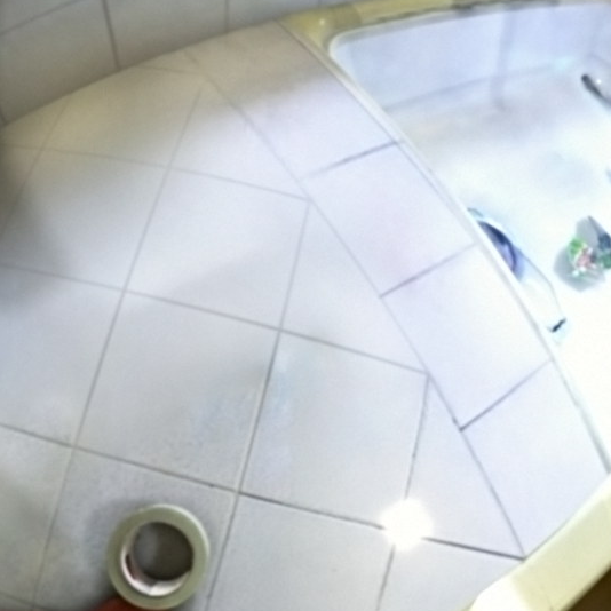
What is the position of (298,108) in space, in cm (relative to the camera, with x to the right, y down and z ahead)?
(0.0, -16.8, 41.5)

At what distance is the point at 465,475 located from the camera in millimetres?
328

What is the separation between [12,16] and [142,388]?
0.942 ft

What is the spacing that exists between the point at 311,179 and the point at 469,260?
0.136 metres

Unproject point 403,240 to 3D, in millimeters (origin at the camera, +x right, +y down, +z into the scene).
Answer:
(75, -50, 383)

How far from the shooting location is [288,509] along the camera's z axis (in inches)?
11.69

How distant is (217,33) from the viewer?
0.435m

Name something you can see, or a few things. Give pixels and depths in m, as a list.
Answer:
- crumpled packaging (597, 245): 0.657 m

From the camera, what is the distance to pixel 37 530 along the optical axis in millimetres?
260

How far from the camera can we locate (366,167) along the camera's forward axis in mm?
403

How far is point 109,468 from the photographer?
284 millimetres

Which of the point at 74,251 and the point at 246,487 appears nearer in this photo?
the point at 246,487

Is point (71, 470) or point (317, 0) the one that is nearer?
point (71, 470)

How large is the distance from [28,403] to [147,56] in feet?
1.035

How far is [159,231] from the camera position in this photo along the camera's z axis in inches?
13.71

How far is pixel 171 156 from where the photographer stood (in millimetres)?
374

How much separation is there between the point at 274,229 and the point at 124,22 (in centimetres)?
21.5

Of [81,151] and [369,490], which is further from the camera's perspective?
[81,151]
